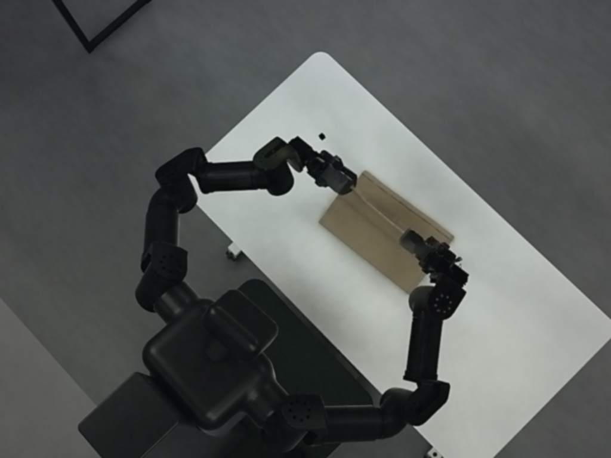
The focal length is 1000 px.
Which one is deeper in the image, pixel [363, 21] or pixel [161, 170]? Pixel [363, 21].
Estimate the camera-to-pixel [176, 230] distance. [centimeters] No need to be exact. ~245 cm.
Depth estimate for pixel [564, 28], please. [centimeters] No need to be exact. ~383 cm.
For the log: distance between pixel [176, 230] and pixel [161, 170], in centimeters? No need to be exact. ~17 cm.
